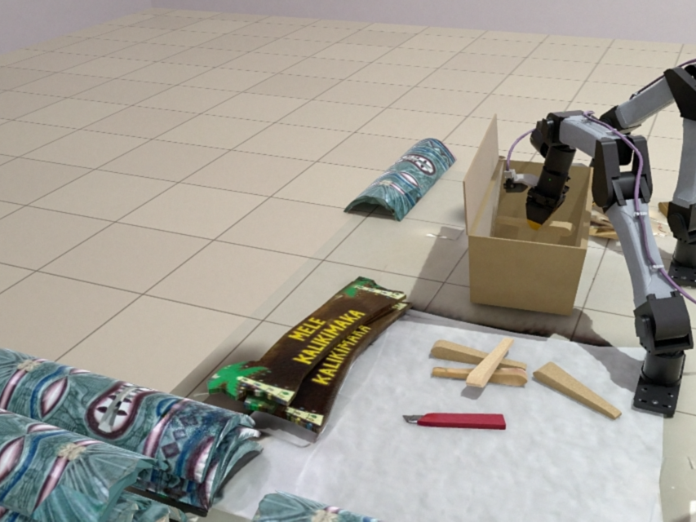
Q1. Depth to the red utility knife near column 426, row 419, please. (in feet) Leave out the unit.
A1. 4.8

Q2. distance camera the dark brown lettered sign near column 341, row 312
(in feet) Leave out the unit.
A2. 5.7

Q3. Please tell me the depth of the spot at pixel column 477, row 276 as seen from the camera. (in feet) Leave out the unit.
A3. 5.8

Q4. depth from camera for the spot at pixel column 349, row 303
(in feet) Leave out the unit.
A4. 5.8

